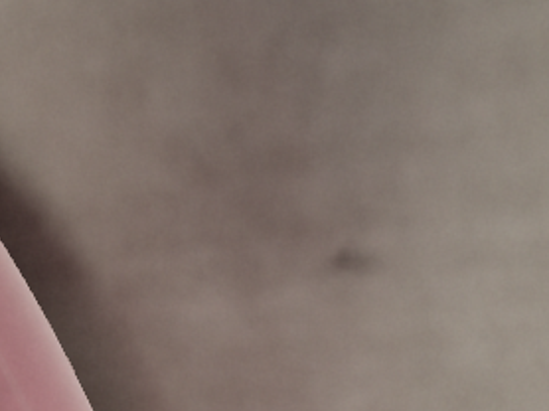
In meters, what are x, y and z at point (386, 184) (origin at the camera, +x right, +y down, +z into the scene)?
(0.008, -0.002, 0.077)

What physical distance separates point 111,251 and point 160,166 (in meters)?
0.010

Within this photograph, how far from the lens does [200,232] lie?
0.279 ft

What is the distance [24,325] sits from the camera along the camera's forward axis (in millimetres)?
71

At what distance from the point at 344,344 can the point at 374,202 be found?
13 millimetres

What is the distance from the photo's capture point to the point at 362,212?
78 millimetres

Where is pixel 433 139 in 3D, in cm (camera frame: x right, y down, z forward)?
(1.2, -0.5, 7.4)

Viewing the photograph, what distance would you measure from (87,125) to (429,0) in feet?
0.104

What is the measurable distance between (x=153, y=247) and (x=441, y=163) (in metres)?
0.027

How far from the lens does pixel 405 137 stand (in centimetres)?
7.5

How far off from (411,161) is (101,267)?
31 millimetres

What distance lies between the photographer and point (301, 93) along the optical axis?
7.8 cm

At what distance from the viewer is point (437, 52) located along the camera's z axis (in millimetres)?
72

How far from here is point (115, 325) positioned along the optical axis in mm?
92

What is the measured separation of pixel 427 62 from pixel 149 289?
3.3 centimetres

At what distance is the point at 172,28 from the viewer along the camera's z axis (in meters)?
0.081

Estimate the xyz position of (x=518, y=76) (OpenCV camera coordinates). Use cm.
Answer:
(1.7, -0.9, 7.0)

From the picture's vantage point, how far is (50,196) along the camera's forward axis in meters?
0.091
